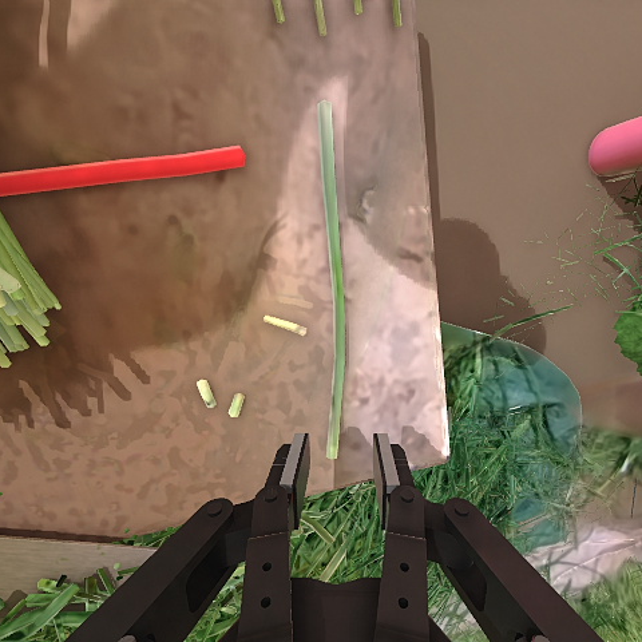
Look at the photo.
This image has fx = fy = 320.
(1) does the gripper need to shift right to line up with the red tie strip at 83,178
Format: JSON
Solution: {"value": false}
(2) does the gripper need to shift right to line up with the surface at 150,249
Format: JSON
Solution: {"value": false}
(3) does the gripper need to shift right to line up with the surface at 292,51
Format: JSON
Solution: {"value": false}
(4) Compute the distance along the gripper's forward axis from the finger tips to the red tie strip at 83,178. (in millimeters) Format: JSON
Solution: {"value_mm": 52}
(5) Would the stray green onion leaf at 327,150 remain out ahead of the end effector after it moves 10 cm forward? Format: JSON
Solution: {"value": false}
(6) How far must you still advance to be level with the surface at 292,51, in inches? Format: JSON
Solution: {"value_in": 2.8}
